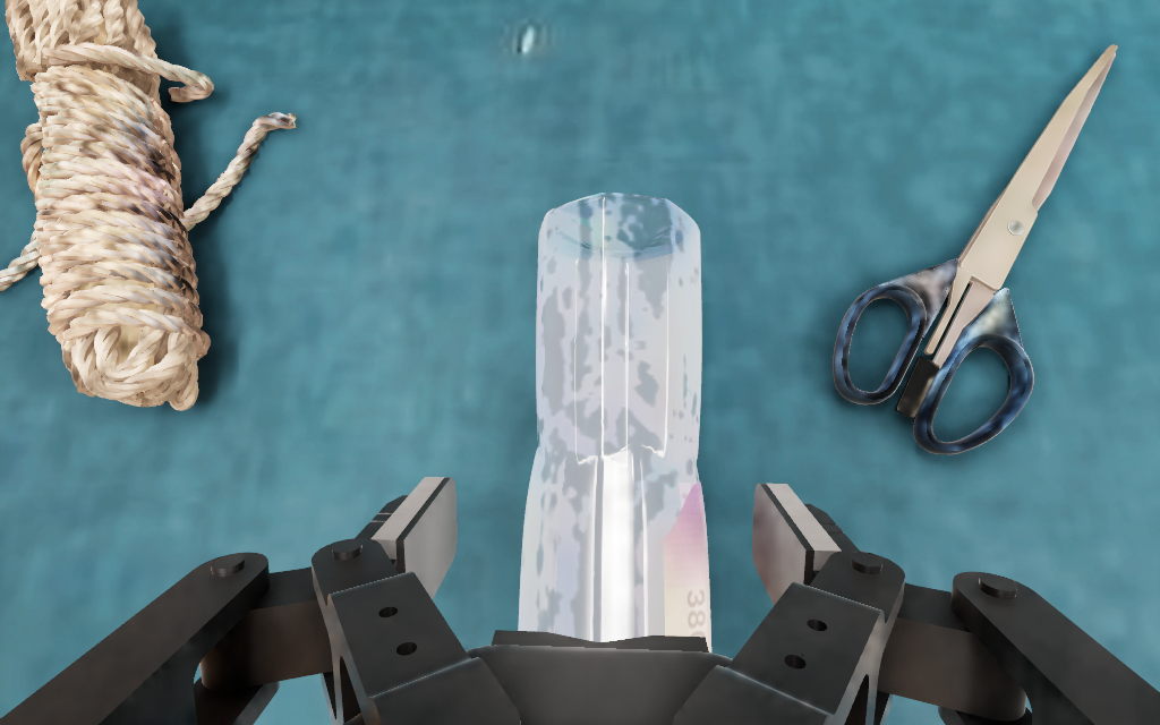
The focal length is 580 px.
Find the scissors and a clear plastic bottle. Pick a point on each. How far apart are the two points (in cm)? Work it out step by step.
Scissors: pixel (983, 254), depth ≈ 20.9 cm
Clear plastic bottle: pixel (637, 506), depth ≈ 15.0 cm
Difference across the image ≈ 15.2 cm
Depth difference = 20.9 - 15.0 = 5.9 cm
Total distance = √(difference across the image² + depth difference²) = √(15.2² + 5.9²) = 16.3 cm
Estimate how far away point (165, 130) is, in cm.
22.7
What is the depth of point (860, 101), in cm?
23.2
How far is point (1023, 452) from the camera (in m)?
0.201
